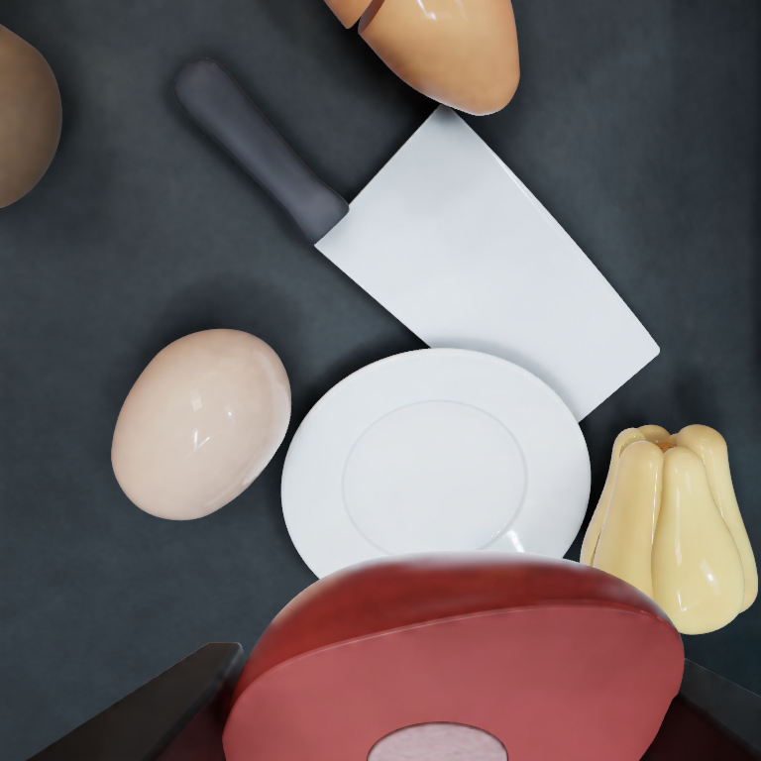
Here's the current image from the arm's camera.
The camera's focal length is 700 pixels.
L/R offset to the egg from the tips? -> Should be 0.051 m left.
Can you tell me how I should move the hand, sideways, vertically and forward or back, to get to the white rectangular kitchen utensil @ (425, 243)? -> Head 0.008 m right, 0.058 m up and 0.125 m forward.
Vertically, in the gripper's view, how far is the egg from the jaws' center line? -> The egg is 0.003 m up.
What's the left-right separation from the fingertips to the yellow pepper @ (673, 548)? -> Roughly 0.076 m right.
The egg is how far from the camera? -> 0.179 m or so.
For this image, determine the depth of the yellow pepper @ (673, 548). -> About 0.194 m from the camera.
